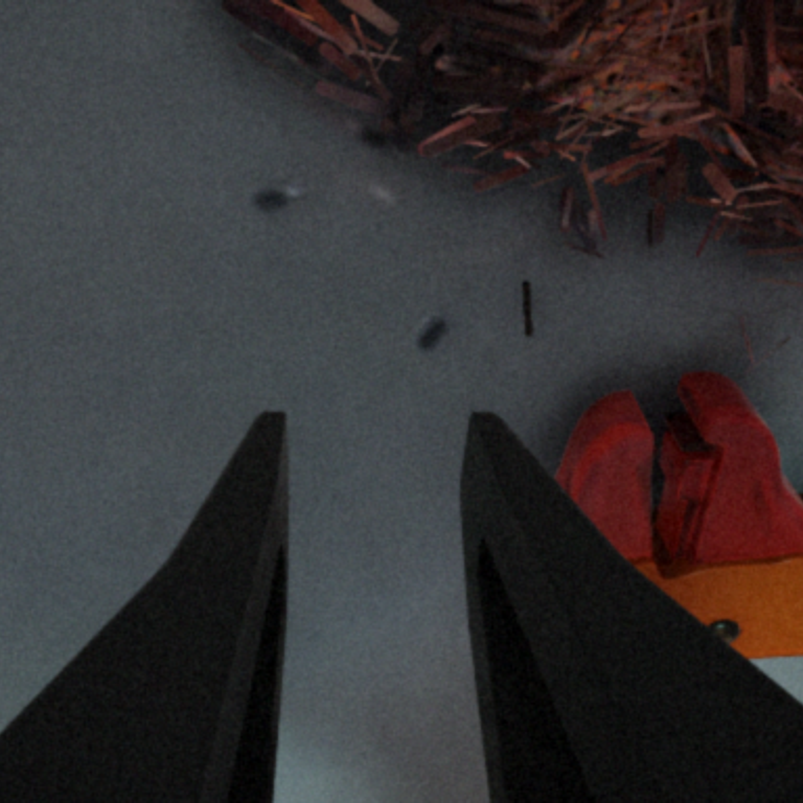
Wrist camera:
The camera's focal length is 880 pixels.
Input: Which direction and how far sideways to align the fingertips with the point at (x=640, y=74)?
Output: 4.0cm to the right
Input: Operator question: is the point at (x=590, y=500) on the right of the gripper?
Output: yes
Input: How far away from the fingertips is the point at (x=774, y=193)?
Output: 8.9cm
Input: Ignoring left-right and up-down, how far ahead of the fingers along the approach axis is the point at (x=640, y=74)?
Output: 5.1cm
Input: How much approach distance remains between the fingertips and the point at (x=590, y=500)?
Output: 3.2cm
